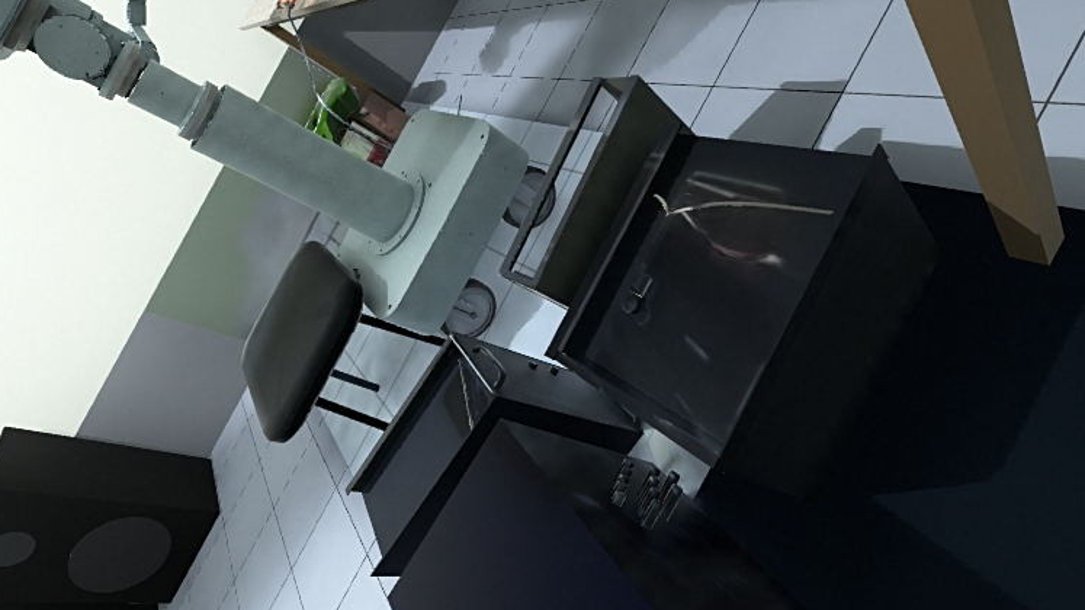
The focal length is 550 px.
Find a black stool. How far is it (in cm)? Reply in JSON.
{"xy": [297, 308], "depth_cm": 150.0}
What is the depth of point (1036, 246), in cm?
73.9
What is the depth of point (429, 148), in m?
1.522
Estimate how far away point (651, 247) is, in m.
0.892
